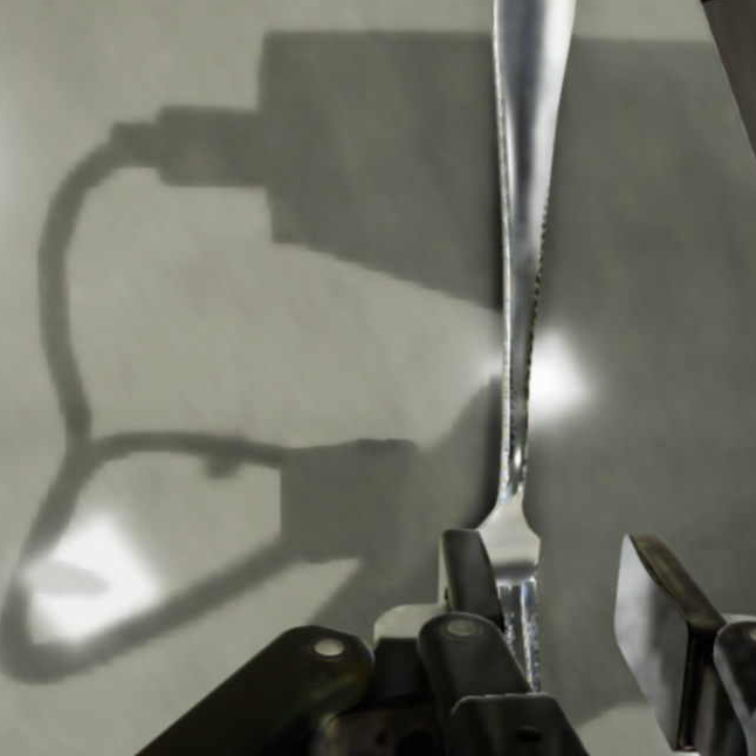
left/right shift for the spot at 447,43: Left 1.7 cm.
forward end effector travel left to the silver fork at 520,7: 6.1 cm.
the spot at 444,368 approach-axis distance ahead of gripper: 6.1 cm.
gripper line to the silver fork, vertical (wrist cam): Up 11.1 cm.
